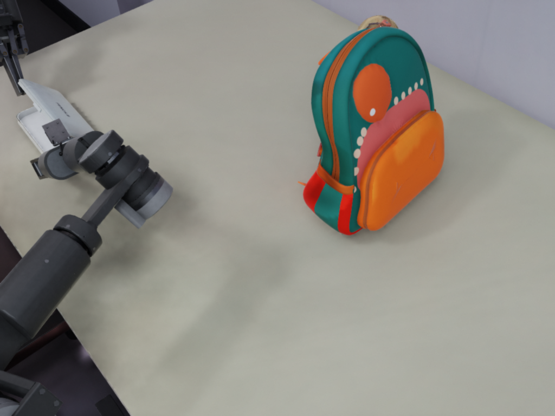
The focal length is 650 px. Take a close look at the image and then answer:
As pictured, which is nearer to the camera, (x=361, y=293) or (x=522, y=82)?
(x=361, y=293)

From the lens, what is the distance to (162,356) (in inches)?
32.57

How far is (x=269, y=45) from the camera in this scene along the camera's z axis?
1336mm

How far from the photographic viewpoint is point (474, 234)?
36.98 inches

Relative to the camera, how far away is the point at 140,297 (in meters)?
0.896

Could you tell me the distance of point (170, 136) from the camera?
114.5cm

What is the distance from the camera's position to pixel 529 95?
1101mm

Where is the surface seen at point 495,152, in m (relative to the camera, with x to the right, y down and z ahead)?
(0.354, -0.090, 1.062)

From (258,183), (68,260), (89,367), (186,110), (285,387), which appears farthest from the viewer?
(89,367)

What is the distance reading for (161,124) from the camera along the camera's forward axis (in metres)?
1.170

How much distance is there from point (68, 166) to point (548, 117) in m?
0.770

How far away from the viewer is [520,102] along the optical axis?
1.124 metres

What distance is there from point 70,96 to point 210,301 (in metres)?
0.588

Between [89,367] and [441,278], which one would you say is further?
[89,367]

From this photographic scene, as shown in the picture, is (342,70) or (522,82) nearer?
(342,70)

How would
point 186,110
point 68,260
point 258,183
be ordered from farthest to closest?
point 186,110 → point 258,183 → point 68,260

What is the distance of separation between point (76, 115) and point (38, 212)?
20.1 centimetres

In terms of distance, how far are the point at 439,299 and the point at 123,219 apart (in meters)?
0.484

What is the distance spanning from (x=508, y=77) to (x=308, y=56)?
38.8cm

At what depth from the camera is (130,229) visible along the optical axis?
988mm

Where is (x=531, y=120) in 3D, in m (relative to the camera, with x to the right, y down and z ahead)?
(0.433, -0.149, 1.114)

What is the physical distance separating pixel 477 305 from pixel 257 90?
592mm

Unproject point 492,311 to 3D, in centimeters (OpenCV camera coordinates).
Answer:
(27.9, 13.4, 84.4)
